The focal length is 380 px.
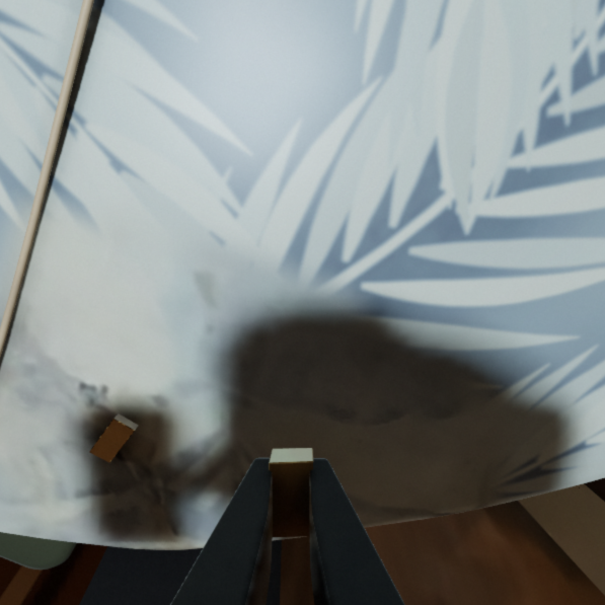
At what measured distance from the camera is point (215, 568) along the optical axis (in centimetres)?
6.4

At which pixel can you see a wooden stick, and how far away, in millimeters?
(4, 327), 151 millimeters

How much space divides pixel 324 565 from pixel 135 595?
30.9cm

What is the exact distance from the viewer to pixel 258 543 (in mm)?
68

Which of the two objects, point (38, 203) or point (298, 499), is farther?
point (38, 203)

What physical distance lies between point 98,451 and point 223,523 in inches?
4.85

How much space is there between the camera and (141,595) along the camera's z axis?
294 millimetres

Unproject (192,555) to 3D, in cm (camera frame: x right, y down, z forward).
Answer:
(-9.0, 20.4, 33.1)

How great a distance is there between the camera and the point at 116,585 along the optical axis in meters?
0.295

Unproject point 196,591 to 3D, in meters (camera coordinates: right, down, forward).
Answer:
(-0.016, 0.042, 0.060)

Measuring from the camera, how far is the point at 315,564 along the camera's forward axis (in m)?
0.074

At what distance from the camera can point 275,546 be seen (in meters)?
0.359

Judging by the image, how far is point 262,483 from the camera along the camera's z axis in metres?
0.081

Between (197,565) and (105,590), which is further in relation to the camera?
(105,590)

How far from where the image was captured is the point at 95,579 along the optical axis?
29.5cm

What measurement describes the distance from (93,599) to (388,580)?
31.7 cm

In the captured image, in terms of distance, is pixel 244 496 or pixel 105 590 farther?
pixel 105 590
